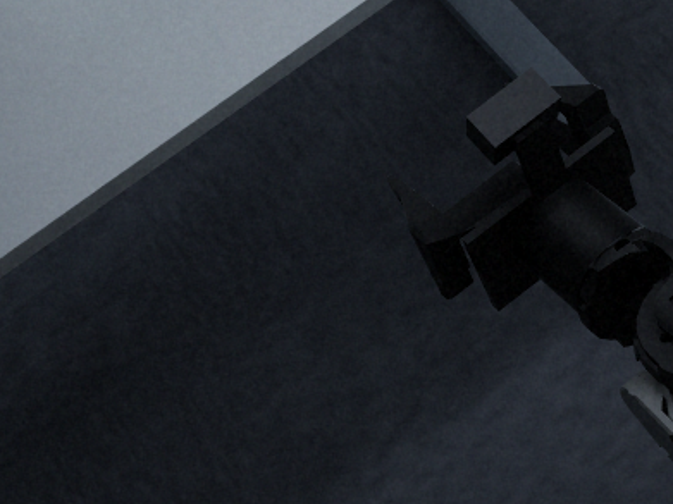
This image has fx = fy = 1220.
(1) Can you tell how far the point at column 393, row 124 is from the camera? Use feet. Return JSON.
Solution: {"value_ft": 5.6}
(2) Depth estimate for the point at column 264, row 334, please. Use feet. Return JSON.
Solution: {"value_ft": 5.3}
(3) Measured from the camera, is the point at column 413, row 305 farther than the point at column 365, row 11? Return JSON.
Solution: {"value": true}
